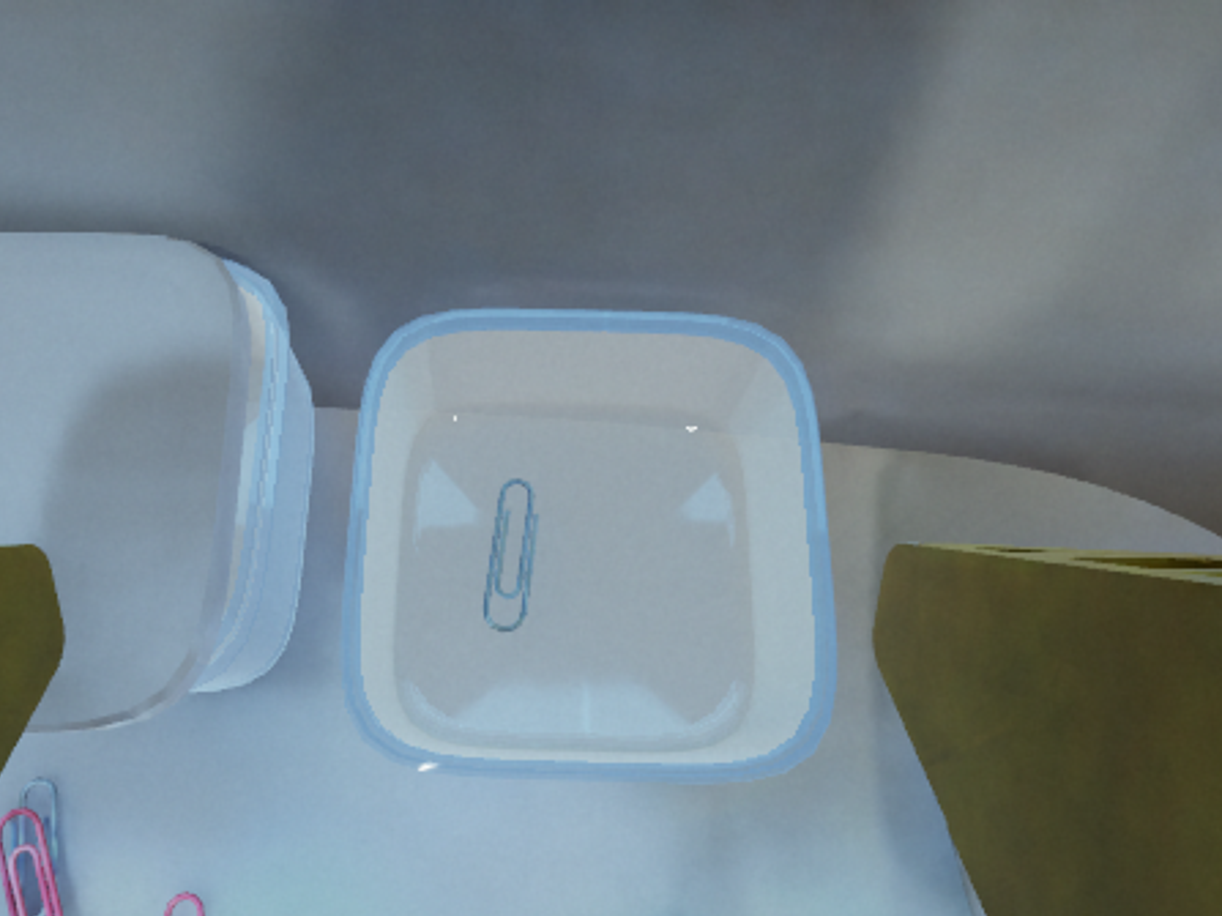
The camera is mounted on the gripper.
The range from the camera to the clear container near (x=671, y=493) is 17.0cm.
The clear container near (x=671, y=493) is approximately 7.5cm in width.
